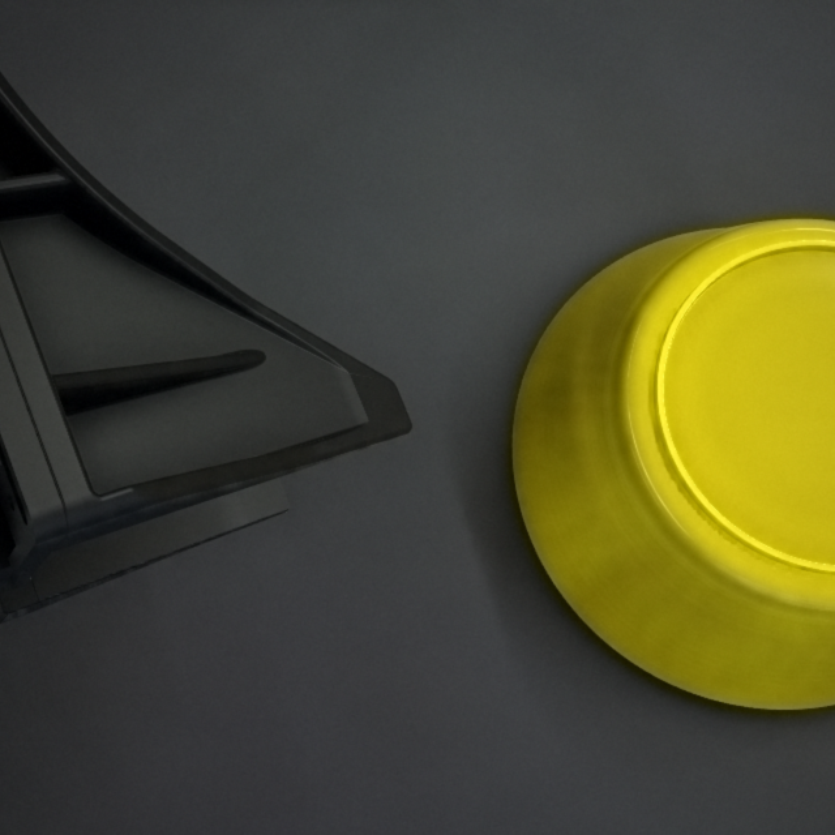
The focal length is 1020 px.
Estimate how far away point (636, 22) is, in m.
0.419
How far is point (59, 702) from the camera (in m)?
0.331
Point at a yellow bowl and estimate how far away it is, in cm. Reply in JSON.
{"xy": [684, 397], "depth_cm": 30.5}
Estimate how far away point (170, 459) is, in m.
0.188
